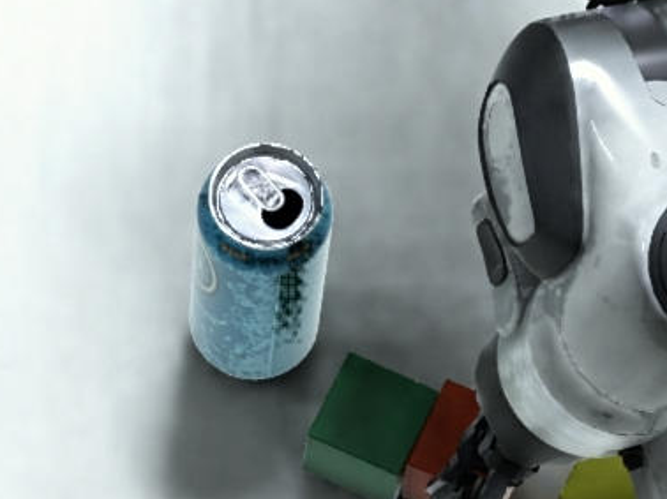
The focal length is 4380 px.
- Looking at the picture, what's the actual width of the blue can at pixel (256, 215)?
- about 6 centimeters
